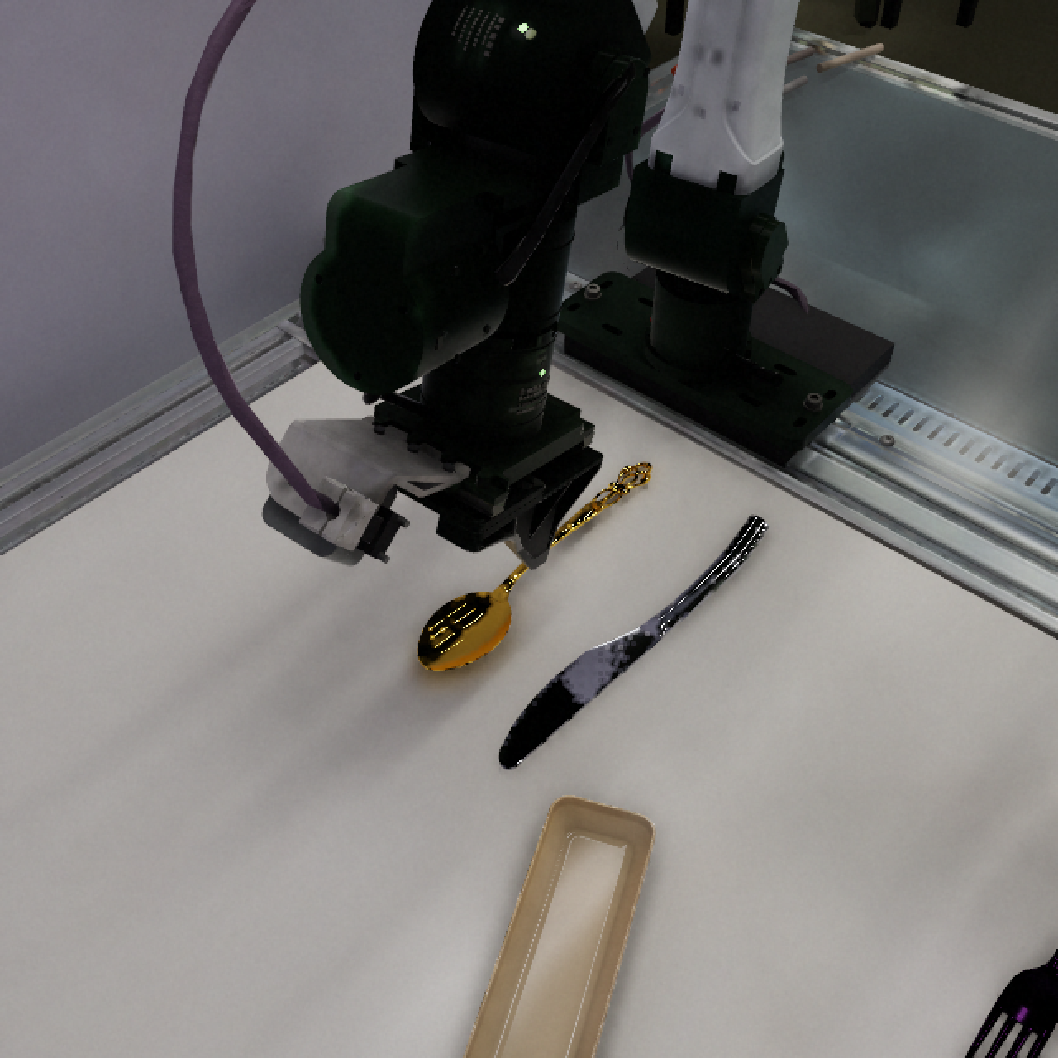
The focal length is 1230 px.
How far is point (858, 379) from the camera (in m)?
0.799
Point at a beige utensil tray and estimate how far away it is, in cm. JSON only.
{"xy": [571, 895], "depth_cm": 55.8}
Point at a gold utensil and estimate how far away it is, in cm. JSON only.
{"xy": [467, 629], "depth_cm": 66.9}
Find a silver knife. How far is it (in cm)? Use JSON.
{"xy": [576, 681], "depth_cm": 64.3}
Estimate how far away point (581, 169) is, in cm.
46.6
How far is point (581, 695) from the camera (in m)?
0.637
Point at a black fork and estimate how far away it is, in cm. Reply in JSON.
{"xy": [1025, 1009], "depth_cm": 52.1}
